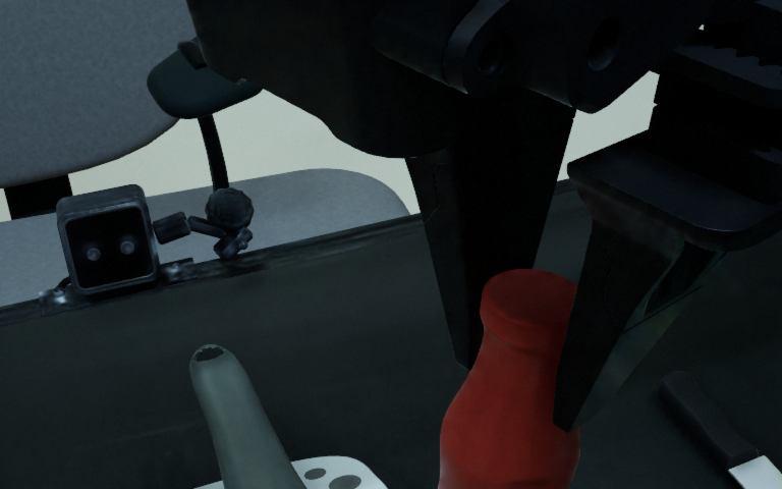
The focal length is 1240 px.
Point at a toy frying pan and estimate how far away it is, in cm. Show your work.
Location: (235, 430)
Edges: (212, 439), (264, 412)
Size in the image = √((264 - 212)² + (439 - 412)²) = 59 px
Real size ≈ 2.2 cm
Depth = focal length × real size / size in the image = 1240 × 2.2 / 59 = 46.2 cm
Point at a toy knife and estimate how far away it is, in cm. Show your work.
Location: (737, 463)
Edges: (703, 450), (729, 426)
Size in the image = √((729 - 703)² + (450 - 426)²) = 35 px
Real size ≈ 1.5 cm
Depth = focal length × real size / size in the image = 1240 × 1.5 / 35 = 53.1 cm
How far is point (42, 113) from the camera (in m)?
1.224
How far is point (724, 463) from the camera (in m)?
0.505
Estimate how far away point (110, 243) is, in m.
0.620
